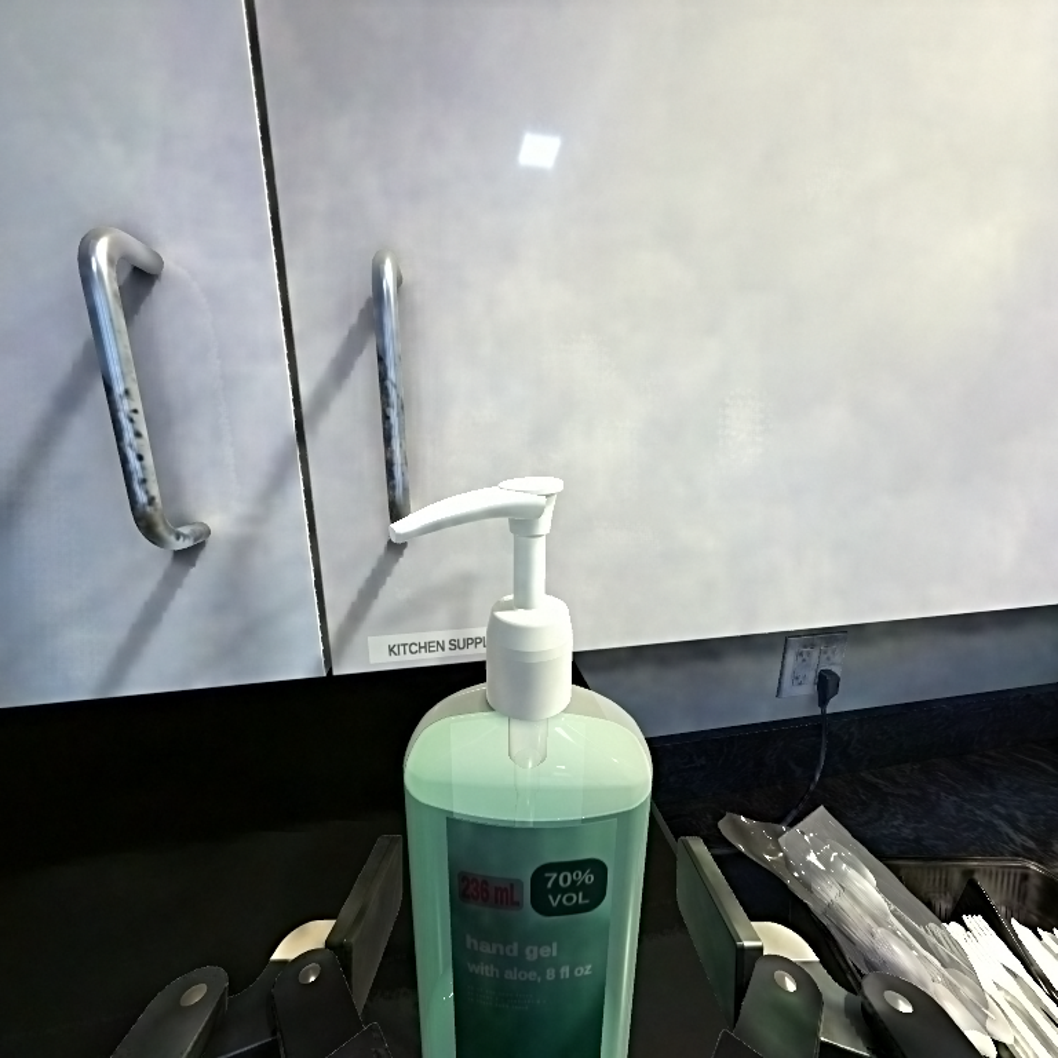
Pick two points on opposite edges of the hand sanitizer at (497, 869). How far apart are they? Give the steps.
Real span ≈ 6.8 cm
Opposite edges: (409, 869), (644, 869)
Span in the image = 644 − 409 = 235 px
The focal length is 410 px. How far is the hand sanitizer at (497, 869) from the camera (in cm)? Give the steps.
Depth = focal length × real span / span in the image = 410 × 6.8 / 235 = 11.9 cm
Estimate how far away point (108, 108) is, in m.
0.138
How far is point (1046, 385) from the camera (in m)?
0.237
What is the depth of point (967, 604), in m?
0.264
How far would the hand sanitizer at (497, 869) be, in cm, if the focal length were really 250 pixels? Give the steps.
Depth = focal length × real span / span in the image = 250 × 6.8 / 235 = 7.2 cm
